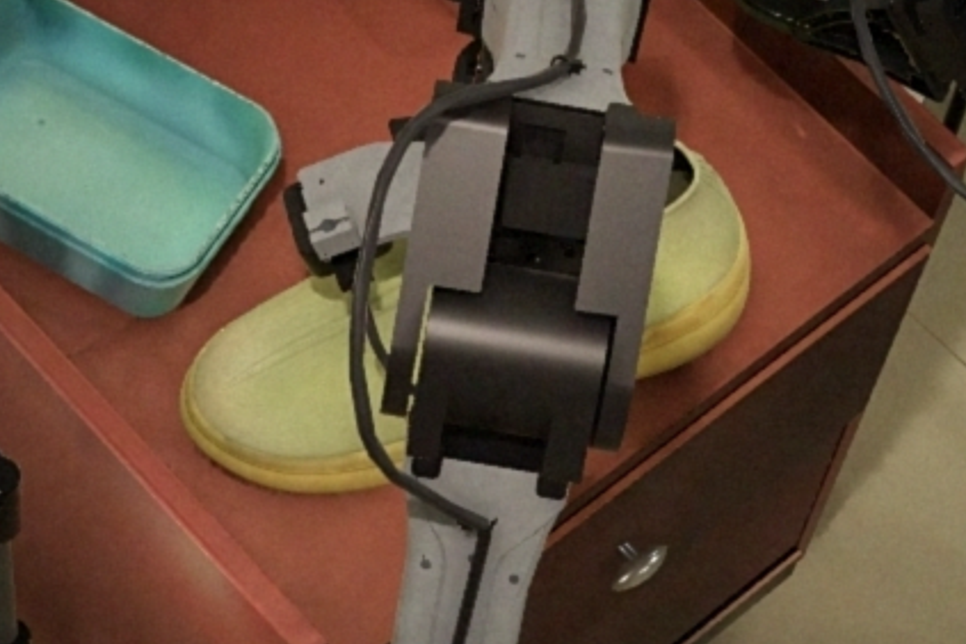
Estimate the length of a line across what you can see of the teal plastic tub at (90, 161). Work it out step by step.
True size ≈ 12.2 cm
Edge pixels: (21, 253), (140, 41)
Size in the image = √((140 - 21)² + (253 - 41)²) = 243 px
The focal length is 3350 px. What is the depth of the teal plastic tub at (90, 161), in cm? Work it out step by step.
Depth = focal length × true size / size in the image = 3350 × 12.2 / 243 = 168.2 cm
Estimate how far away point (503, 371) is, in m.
1.219
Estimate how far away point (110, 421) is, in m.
1.562
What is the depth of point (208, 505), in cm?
160.1
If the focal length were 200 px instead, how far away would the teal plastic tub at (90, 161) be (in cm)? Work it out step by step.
Depth = focal length × true size / size in the image = 200 × 12.2 / 243 = 10.0 cm
